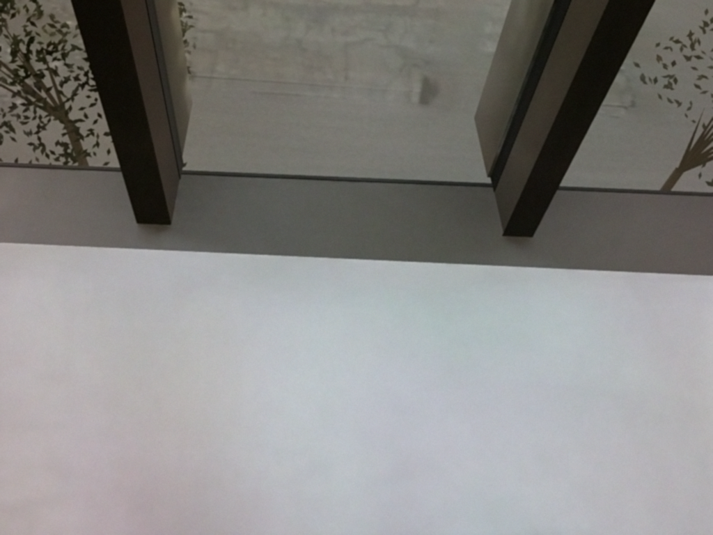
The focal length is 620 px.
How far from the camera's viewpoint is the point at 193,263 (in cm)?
42.0

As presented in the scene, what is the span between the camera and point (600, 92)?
3.349 ft

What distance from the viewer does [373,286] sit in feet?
1.39

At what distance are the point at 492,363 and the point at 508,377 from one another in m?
0.01

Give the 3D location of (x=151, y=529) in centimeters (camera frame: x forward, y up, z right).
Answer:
(31.9, -13.6, -10.6)

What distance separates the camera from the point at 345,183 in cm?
136.9

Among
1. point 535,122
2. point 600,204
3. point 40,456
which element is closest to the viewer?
point 40,456

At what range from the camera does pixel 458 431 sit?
0.37 meters

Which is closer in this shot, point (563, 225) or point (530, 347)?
point (530, 347)

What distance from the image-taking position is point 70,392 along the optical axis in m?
0.36

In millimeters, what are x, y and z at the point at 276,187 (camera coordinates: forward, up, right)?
(1342, 174, -174)

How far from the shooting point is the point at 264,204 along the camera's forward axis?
1.31 metres

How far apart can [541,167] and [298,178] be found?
52.0 cm

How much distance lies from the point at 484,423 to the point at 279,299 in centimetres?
15.3

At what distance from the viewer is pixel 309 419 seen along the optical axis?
36.2 centimetres

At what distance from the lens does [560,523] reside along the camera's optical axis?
341mm

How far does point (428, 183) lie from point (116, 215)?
67.1 cm

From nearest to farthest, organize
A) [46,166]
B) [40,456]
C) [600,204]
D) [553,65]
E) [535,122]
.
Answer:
[40,456] → [553,65] → [535,122] → [46,166] → [600,204]

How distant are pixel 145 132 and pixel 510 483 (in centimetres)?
90.7

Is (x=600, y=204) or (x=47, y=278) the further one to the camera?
(x=600, y=204)

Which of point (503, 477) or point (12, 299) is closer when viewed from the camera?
point (503, 477)

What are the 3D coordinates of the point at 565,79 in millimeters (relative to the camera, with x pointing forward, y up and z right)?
(1039, 317, 352)

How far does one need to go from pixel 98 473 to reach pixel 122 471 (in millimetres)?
12
